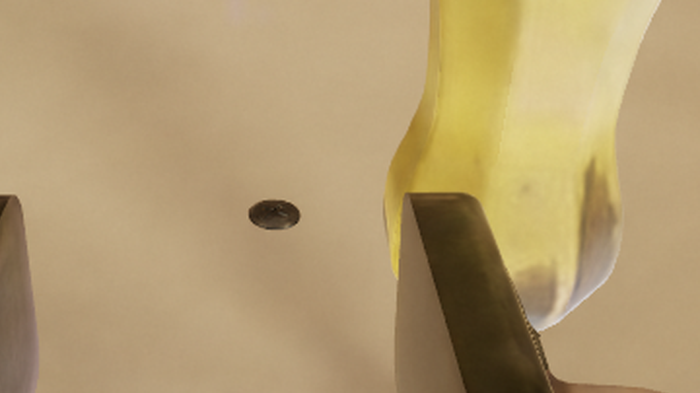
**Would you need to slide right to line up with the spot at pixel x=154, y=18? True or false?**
False

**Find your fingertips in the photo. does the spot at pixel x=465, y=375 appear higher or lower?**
The spot at pixel x=465, y=375 is lower in the photo.

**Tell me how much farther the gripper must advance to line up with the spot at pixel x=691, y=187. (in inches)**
The approach depth from the fingertips to the spot at pixel x=691, y=187 is about 6.1 in.

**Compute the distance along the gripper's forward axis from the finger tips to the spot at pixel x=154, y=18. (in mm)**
To be level with the spot at pixel x=154, y=18, the gripper must still advance 261 mm.

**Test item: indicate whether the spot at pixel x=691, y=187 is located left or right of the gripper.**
In the photo, the spot at pixel x=691, y=187 is found to the right of the gripper.

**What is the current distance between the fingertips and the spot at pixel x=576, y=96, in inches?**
From the fingertips, the distance to the spot at pixel x=576, y=96 comes to 2.1 in.

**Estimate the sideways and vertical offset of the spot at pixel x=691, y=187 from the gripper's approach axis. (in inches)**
Aligning the claw with the spot at pixel x=691, y=187 in the tool frame takes 4.7 in to the right and 2.7 in down.

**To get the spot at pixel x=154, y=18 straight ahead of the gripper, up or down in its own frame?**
For pointing at the spot at pixel x=154, y=18, the required vertical shift in the gripper's frame is down.

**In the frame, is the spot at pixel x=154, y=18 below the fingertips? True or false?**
False.

